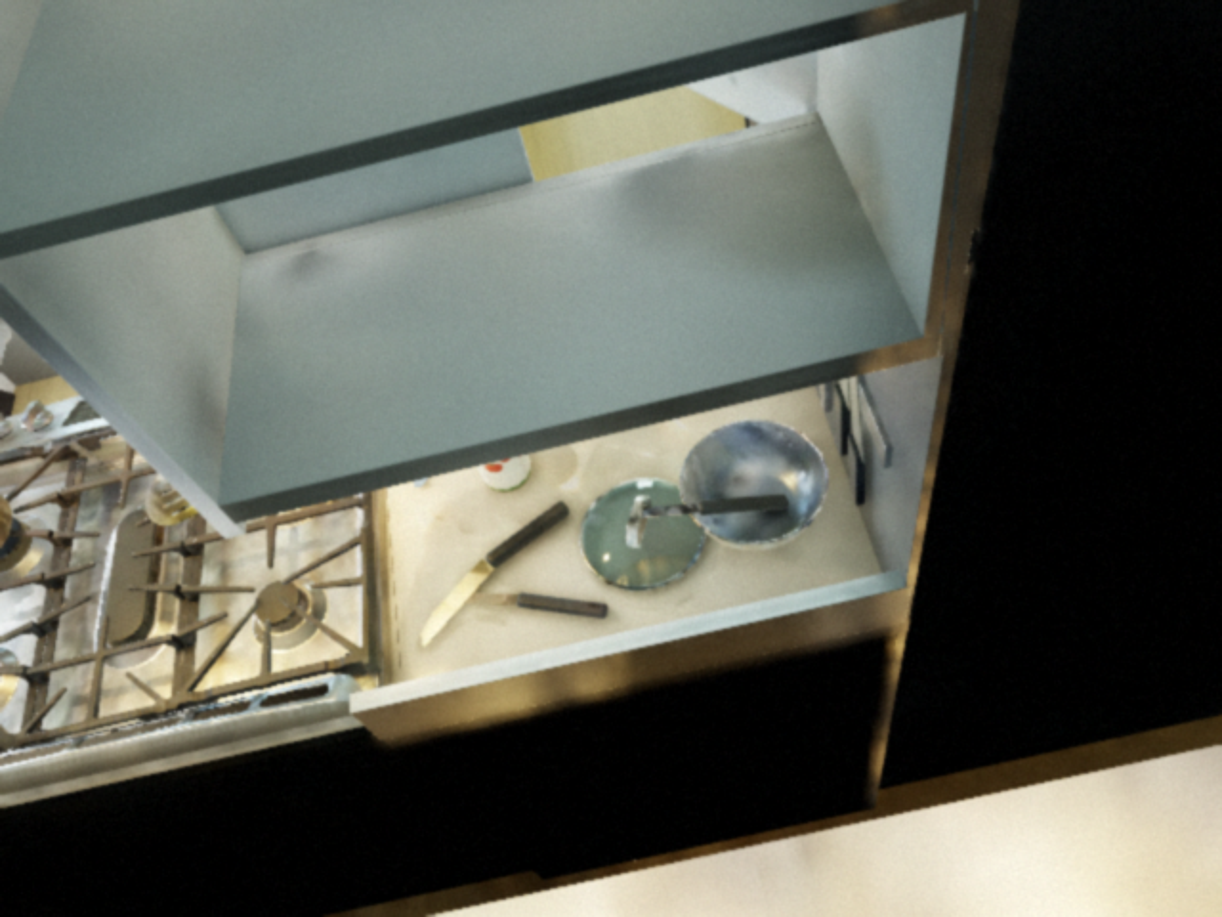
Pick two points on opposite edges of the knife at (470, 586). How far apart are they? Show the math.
Real size ~ 26.5 cm
Edge pixels: (420, 633), (563, 501)
Apparent size = sqrt((563 - 420)**2 + (633 - 501)**2) = 195 px
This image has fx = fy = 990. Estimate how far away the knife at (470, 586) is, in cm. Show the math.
Depth = focal length * real size / apparent size = 990 * 26.5 / 195 = 134.5 cm
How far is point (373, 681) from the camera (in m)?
1.305
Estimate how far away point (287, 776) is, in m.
1.385
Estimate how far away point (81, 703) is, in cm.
140.7
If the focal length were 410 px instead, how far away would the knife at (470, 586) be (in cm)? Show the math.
Depth = focal length * real size / apparent size = 410 * 26.5 / 195 = 55.7 cm
